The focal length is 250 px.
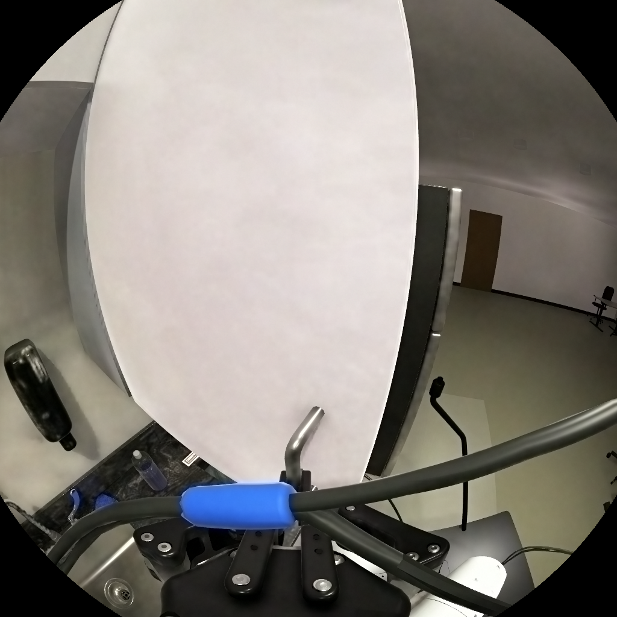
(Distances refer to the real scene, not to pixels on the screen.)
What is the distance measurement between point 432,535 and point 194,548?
0.107m

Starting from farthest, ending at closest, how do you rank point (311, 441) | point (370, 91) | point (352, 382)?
point (311, 441)
point (352, 382)
point (370, 91)

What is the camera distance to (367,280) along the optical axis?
0.095m

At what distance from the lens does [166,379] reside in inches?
8.76

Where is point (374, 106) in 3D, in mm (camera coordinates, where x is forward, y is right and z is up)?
(69, 24, 75)

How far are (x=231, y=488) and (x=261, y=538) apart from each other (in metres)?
0.056

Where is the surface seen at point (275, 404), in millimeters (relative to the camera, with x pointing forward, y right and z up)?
(147, -21, -60)

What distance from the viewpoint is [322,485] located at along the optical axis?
0.530 ft

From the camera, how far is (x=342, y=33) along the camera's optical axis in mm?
57

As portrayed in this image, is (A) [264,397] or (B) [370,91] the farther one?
(A) [264,397]

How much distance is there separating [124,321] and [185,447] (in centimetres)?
74.1

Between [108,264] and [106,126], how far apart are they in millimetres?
162

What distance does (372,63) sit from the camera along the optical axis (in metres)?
0.060

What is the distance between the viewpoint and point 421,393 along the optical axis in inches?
42.30

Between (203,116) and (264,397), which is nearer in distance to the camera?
(203,116)

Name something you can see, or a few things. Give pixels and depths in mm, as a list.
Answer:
- clear bottle (159, 484): 539 mm

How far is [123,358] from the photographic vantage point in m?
0.291

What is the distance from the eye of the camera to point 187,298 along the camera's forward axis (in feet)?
0.505
